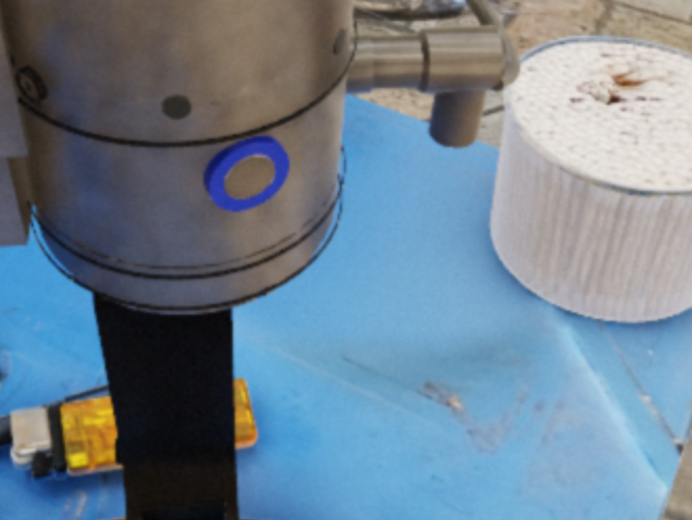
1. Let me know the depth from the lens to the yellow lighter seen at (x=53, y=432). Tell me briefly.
30.9 cm from the camera.
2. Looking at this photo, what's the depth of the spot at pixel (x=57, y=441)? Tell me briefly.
Approximately 30.8 cm.
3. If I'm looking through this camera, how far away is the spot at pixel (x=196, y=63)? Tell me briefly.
Depth: 12.4 cm.
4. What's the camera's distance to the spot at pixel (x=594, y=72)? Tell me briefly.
Roughly 38.1 cm from the viewpoint.
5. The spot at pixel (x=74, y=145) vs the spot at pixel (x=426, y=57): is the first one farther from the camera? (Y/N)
N
